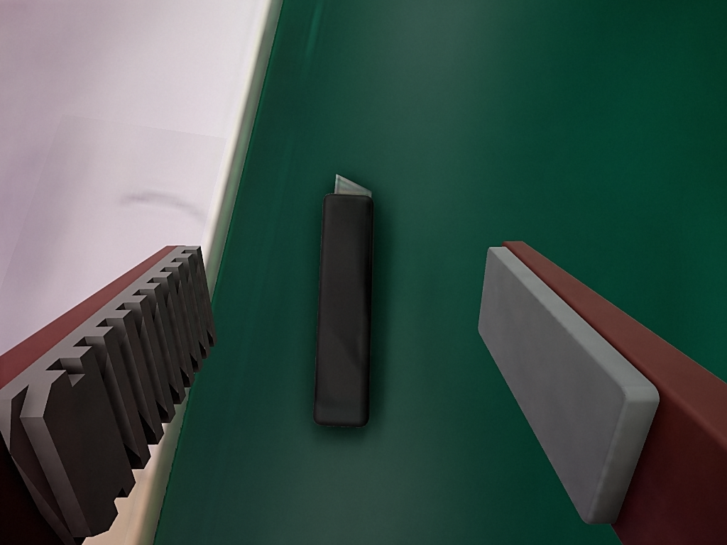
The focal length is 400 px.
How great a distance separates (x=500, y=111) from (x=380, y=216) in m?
0.084

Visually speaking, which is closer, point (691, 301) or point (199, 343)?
point (199, 343)

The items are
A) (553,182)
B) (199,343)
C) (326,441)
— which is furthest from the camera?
(553,182)

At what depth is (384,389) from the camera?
17.3 cm

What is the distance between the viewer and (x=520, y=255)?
0.218 ft

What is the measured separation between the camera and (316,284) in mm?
183

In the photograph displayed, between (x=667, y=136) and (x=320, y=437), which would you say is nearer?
(x=320, y=437)

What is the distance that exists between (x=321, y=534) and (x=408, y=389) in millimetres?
68

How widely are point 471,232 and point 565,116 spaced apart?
0.080 meters

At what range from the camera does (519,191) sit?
0.633 feet

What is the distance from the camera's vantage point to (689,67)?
0.682 ft

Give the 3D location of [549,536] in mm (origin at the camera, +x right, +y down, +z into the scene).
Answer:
(76, 108, 162)

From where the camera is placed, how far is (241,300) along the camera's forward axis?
0.181 meters

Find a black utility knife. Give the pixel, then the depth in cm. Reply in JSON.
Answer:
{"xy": [340, 287], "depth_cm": 17.0}

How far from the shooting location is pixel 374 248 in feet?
0.613

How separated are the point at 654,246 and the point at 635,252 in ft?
0.034

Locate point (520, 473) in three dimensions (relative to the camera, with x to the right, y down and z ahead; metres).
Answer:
(0.066, 0.085, 0.167)

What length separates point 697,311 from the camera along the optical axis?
0.594ft
